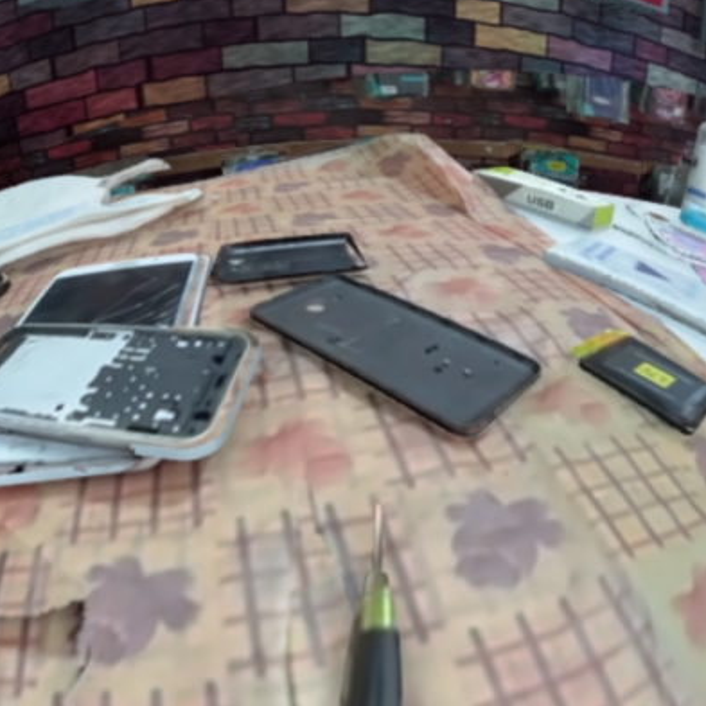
Work out how much farther the small black cover located at (311, 257) lies from the camera than the spot at (306, 335) does. Answer in a sentence.
Answer:
The additional distance from the camera to the small black cover located at (311, 257), beyond the spot at (306, 335), is 8.0 centimetres.
Work out how much farther the spot at (207, 150) lies from the camera than the white carry bag located at (9, 212) does. Answer in a sentence.
Answer:
The additional distance from the camera to the spot at (207, 150), beyond the white carry bag located at (9, 212), is 35.6 centimetres.
Work out how much farther the spot at (387, 141) lies from the camera than the grey phone back cover located at (414, 376) does. Answer in a sentence.
Answer:
The additional distance from the camera to the spot at (387, 141), beyond the grey phone back cover located at (414, 376), is 29.9 centimetres.
Work out how much farther the spot at (74, 388) lies from the camera than the spot at (78, 435) does. Answer in a sentence.
Answer:
The additional distance from the camera to the spot at (74, 388), beyond the spot at (78, 435), is 2.6 centimetres.
Work out how much farther the spot at (697, 236) lies from the camera than the spot at (559, 378) does. Answer in a sentence.
Answer:
The additional distance from the camera to the spot at (697, 236), beyond the spot at (559, 378), is 21.4 centimetres.
How far is the white carry bag located at (9, 212) away from the grey phone back cover located at (414, 376)? Answer in a sentence.
Answer:
A straight line from the white carry bag located at (9, 212) to the grey phone back cover located at (414, 376) would be 42.1 centimetres long.
Based on this photo, what's the distance between the spot at (78, 435) and the small black cover located at (311, 257)? Answer in a sentence.
Answer:
The distance from the spot at (78, 435) to the small black cover located at (311, 257) is 19.3 centimetres.
Give the 3D distance separating the spot at (559, 378) and the spot at (697, 236). Answer in a sentence.
Answer:
The Euclidean distance from the spot at (559, 378) to the spot at (697, 236) measures 36.9 centimetres.
